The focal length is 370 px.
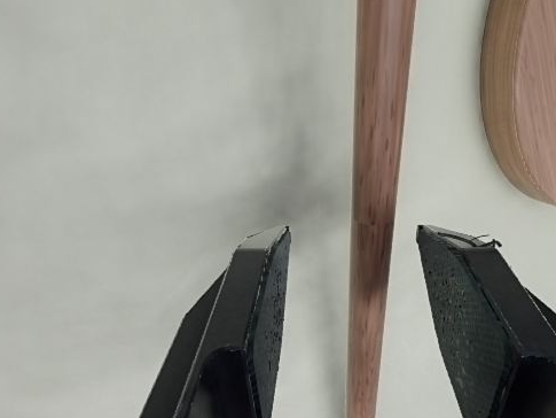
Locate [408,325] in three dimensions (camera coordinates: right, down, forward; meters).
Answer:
(0.060, 0.052, 0.164)

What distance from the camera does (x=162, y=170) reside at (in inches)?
4.21

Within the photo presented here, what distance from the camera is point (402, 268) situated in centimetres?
15.1

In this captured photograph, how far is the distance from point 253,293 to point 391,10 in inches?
2.32

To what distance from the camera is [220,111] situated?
107 millimetres

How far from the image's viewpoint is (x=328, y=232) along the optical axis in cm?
13.3

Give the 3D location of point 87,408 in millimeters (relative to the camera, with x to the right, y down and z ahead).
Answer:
(-59, 63, 123)

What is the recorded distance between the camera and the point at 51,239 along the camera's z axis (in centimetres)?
10.3

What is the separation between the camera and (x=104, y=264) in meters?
0.110

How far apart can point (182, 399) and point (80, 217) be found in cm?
7.1

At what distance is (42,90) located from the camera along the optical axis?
0.092m

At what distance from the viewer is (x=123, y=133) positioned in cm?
10.1

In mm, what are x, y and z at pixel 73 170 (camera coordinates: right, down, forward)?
(-52, -10, 100)

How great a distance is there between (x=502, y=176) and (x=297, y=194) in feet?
0.317

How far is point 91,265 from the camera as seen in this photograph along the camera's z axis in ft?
0.358

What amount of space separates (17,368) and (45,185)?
0.180ft
